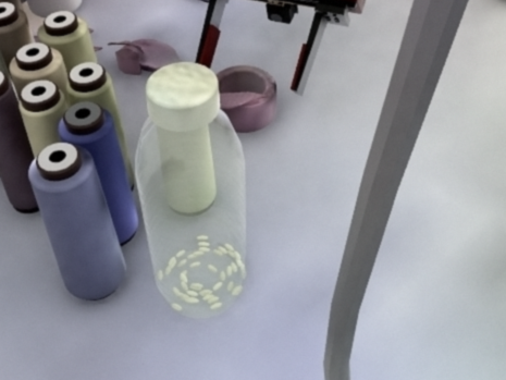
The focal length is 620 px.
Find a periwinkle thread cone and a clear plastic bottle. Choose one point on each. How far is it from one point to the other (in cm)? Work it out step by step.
Periwinkle thread cone: pixel (88, 250), depth ≈ 40.5 cm
Clear plastic bottle: pixel (197, 283), depth ≈ 39.3 cm
Difference in the image plane ≈ 7.3 cm
Depth difference = 40.5 − 39.3 = 1.2 cm
Straight-line distance = √(difference in the image plane² + depth difference²) = √(7.3² + 1.2²) = 7.4 cm
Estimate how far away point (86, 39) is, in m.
0.500
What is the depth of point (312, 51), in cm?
54.7
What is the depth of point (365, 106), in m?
0.577
